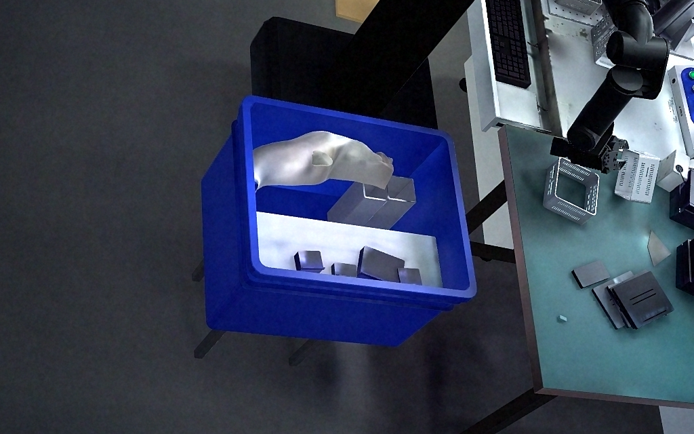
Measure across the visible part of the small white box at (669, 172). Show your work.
True size ≈ 12.2 cm
Opposite edges: (656, 184), (689, 157)
Size in pixels = √((689 − 656)² + (184 − 157)²) = 43 px
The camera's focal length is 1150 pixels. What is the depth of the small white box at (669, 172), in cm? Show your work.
Depth = focal length × true size / size in pixels = 1150 × 12.2 / 43 = 326.3 cm
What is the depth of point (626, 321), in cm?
294.5
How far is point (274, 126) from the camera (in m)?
2.986
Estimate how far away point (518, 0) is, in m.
3.472
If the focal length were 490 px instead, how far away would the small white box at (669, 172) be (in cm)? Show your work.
Depth = focal length × true size / size in pixels = 490 × 12.2 / 43 = 139.0 cm
